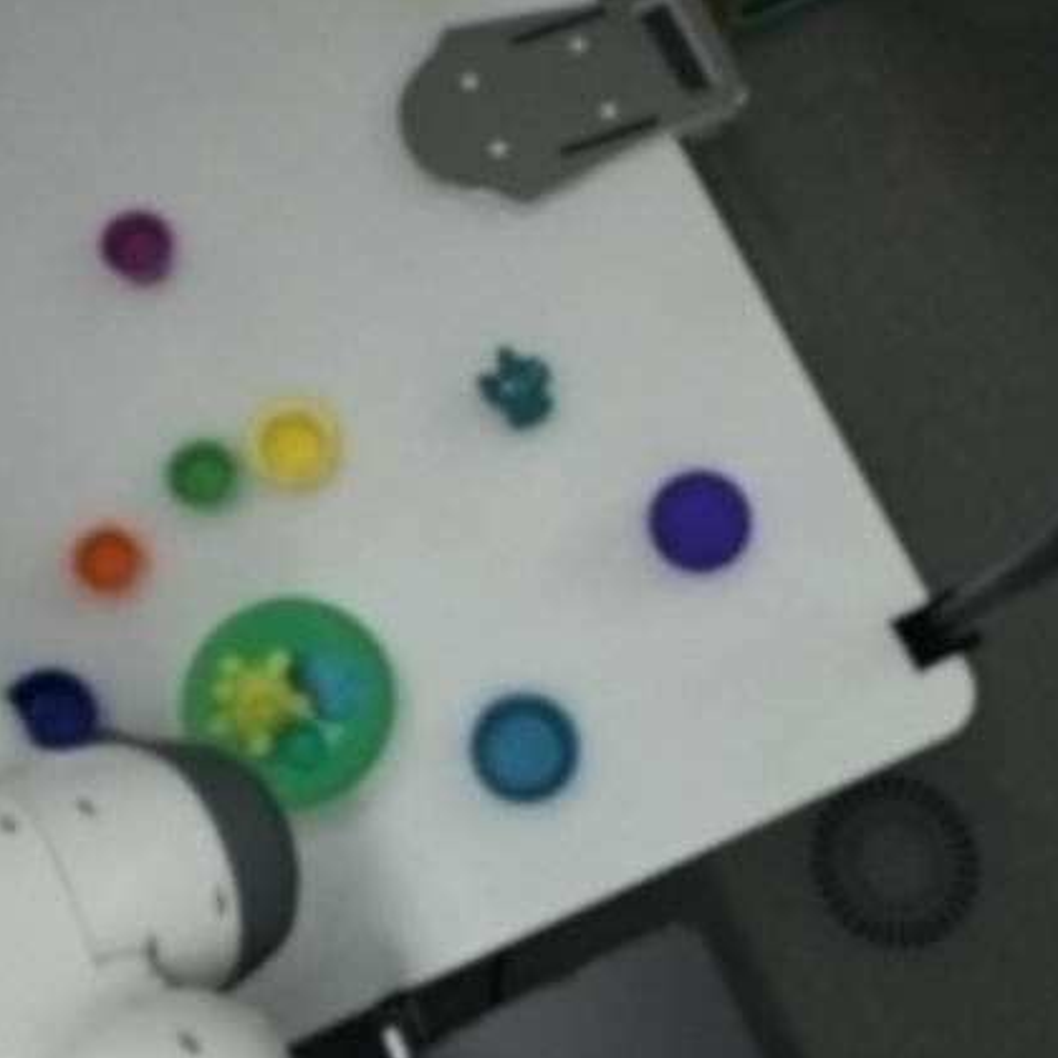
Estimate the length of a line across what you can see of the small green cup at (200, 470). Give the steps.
True size ≈ 6.1 cm
Edge pixels: (200, 436), (200, 511)
Size in pixels = 511 − 436 = 75 px
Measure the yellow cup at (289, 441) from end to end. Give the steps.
True size ≈ 6.5 cm
Edge pixels: (255, 424), (328, 461)
Size in pixels = √((328 − 255)² + (461 − 424)²) = 82 px
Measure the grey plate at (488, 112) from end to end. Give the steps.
True size ≈ 29.4 cm
Edge pixels: (409, 159), (709, 13)
Size in pixels = √((709 − 409)² + (159 − 13)²) = 334 px
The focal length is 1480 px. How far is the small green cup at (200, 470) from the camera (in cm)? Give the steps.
Distance from the camera = focal length × true size / size in pixels = 1480 × 6.1 / 75 = 120.4 cm
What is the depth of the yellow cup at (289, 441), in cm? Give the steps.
Distance from the camera = focal length × true size / size in pixels = 1480 × 6.5 / 82 = 117.3 cm
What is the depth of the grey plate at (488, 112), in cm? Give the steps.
Distance from the camera = focal length × true size / size in pixels = 1480 × 29.4 / 334 = 130.3 cm
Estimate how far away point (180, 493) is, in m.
1.158
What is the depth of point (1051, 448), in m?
1.864
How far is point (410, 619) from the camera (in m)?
1.143
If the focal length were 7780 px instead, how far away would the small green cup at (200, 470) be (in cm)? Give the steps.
Distance from the camera = focal length × true size / size in pixels = 7780 × 6.1 / 75 = 632.8 cm
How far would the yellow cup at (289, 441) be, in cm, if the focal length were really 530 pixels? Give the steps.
Distance from the camera = focal length × true size / size in pixels = 530 × 6.5 / 82 = 42.0 cm
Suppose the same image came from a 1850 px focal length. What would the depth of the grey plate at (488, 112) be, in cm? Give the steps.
Distance from the camera = focal length × true size / size in pixels = 1850 × 29.4 / 334 = 162.8 cm
